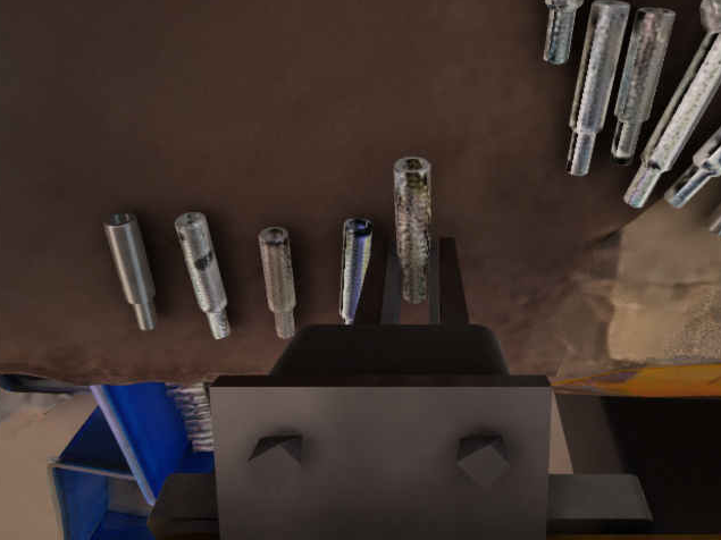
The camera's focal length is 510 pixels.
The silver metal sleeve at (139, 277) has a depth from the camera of 6 inches.
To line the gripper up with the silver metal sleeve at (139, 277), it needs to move 4 inches left.
